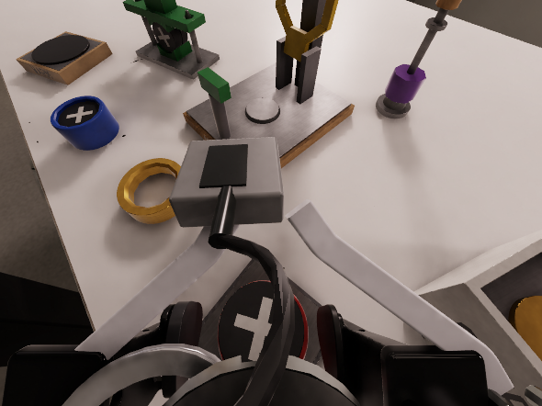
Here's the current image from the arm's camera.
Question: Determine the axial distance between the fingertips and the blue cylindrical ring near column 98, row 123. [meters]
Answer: ~0.110 metres.

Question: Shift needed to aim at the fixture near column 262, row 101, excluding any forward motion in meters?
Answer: 0.000 metres right; 0.216 metres up.

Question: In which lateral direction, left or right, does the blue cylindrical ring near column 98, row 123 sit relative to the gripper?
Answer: Left.

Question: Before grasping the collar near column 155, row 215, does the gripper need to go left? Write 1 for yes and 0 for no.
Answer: 1

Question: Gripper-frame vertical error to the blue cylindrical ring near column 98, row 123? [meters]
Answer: 0.176 metres up.

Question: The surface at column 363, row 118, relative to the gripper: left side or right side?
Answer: Right.

